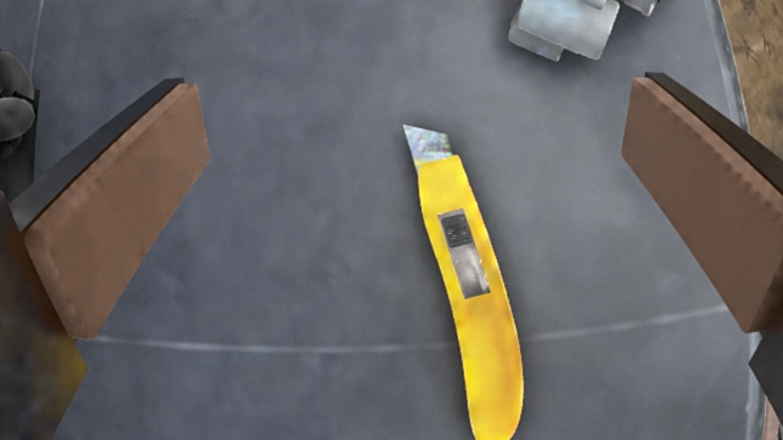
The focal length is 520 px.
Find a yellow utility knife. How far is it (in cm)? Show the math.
Position in the image: (463, 238)
Opposite edges: (446, 287), (500, 275)
Span in the image = √((500 - 446)² + (287 - 275)²) = 55 px
Physical span ≈ 2.3 cm
Distance from the camera = focal length × physical span / span in the image = 520 × 2.3 / 55 = 21.7 cm
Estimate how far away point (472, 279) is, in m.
0.208
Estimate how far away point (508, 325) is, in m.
0.203
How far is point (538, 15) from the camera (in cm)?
21.1
